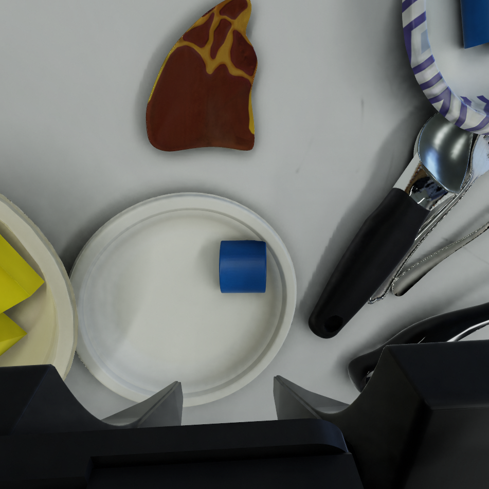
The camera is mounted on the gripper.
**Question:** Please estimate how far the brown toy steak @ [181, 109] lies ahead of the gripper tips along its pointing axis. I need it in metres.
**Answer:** 0.104

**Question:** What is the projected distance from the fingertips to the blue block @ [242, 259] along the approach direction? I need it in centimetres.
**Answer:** 7.9

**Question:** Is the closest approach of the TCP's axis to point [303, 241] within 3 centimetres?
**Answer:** no

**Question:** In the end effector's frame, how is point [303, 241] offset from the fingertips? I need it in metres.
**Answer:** 0.058 right, 0.011 up and 0.109 forward

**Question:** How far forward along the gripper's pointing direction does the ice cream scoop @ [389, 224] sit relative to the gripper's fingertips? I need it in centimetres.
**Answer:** 9.6

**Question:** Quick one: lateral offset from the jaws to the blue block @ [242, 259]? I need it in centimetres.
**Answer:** 1.2 right

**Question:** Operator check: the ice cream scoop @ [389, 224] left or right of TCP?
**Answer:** right

